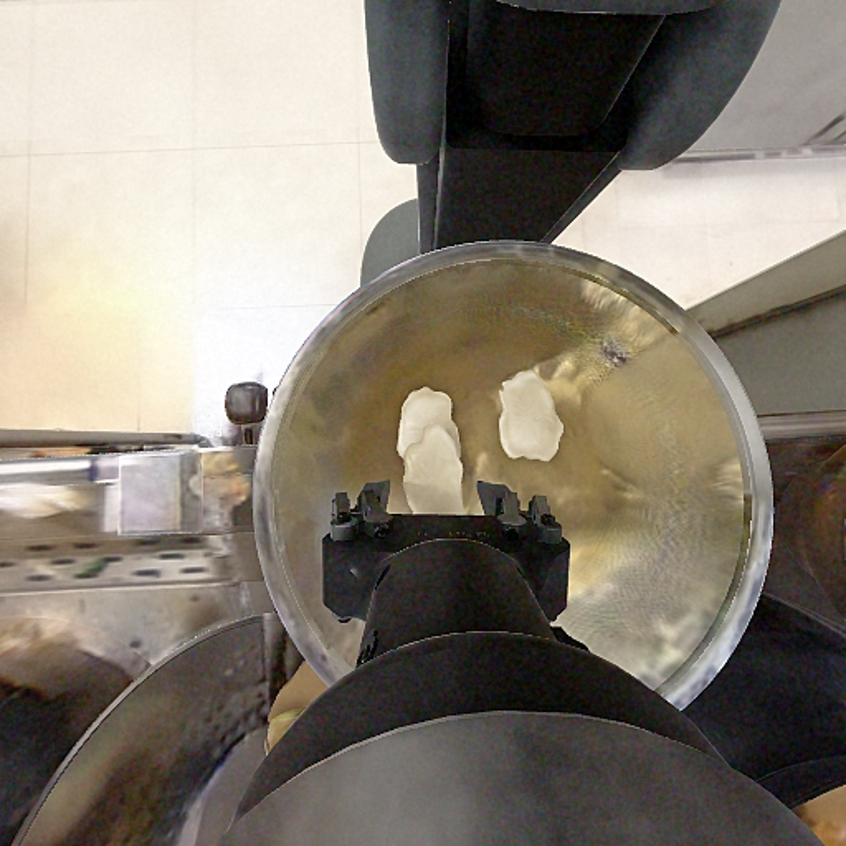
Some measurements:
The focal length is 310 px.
the battered slice located at (442, 496) L-R distance from jaws ... Right: 0.7 cm
the battered slice located at (442, 496) up/down offset (gripper frame) ... Down: 1.3 cm
jaw tips to the battered slice located at (442, 496) forward along the approach axis ... 0.9 cm
camera range to the spot at (519, 480) ... 25.9 cm
Euclidean distance to the spot at (248, 762) from fingertips ... 34.3 cm
depth at the spot at (351, 430) ... 25.3 cm
the spot at (351, 430) left-right offset from the jaws ... Left: 6.6 cm
